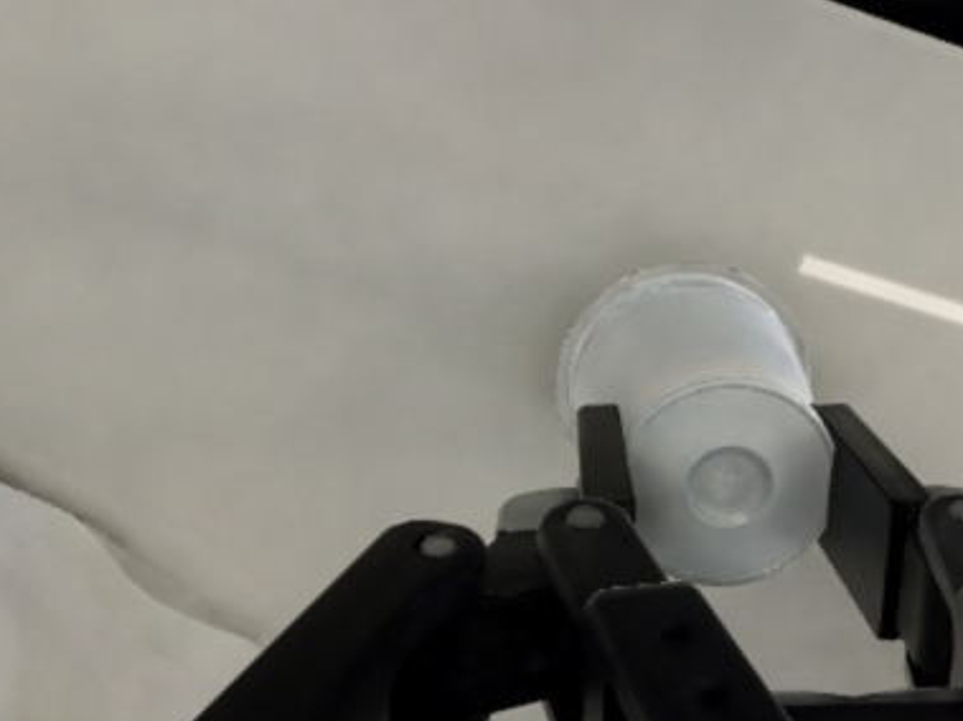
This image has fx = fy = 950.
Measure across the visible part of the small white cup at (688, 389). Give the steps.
Real size ≈ 6.2 cm
Edges: (612, 285), (806, 550)
Size in the image = √((806 − 612)² + (550 − 285)²) = 328 px
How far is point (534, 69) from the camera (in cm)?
20.5
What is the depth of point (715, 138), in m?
0.21
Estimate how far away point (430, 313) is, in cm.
21.8
